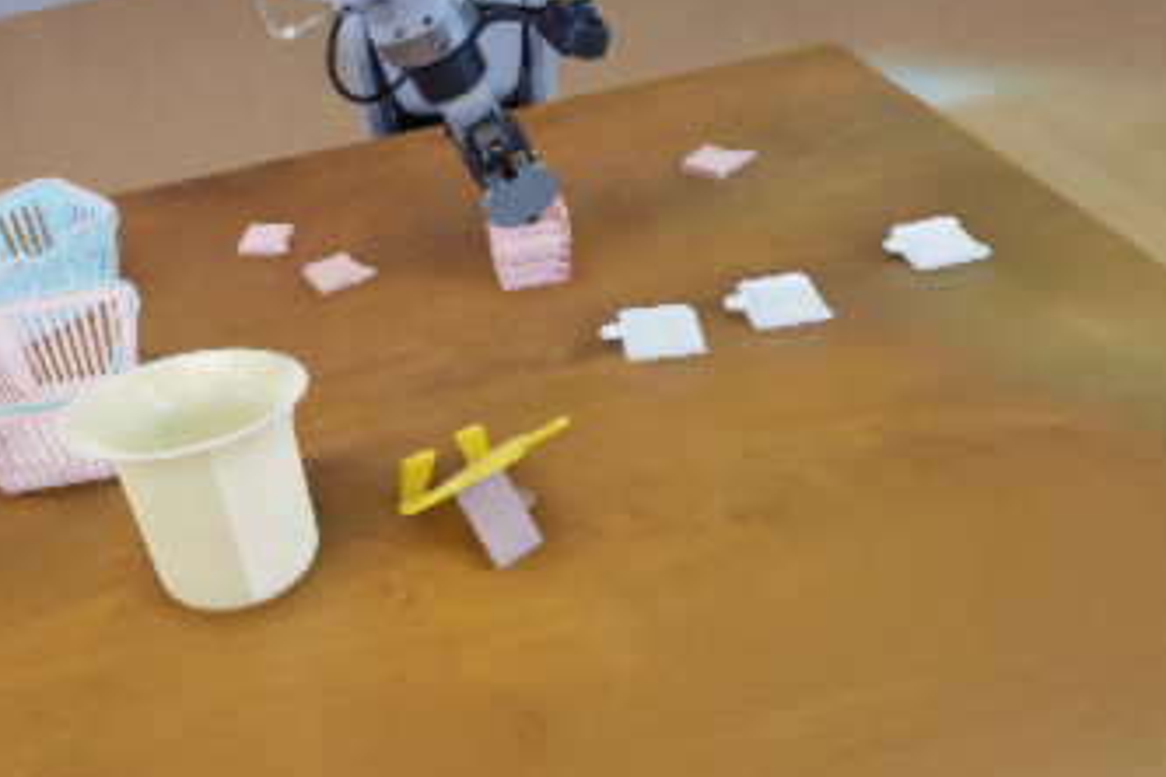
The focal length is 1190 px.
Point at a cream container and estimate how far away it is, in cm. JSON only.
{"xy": [194, 491], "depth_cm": 68.5}
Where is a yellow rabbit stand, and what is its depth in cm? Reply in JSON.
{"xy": [505, 547], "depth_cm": 74.6}
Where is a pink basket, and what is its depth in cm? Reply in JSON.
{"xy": [15, 418], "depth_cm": 80.8}
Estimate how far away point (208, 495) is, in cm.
68.8
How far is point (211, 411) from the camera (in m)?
0.783
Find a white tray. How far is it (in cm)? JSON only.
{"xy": [768, 306], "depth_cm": 93.5}
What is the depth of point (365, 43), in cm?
132.6
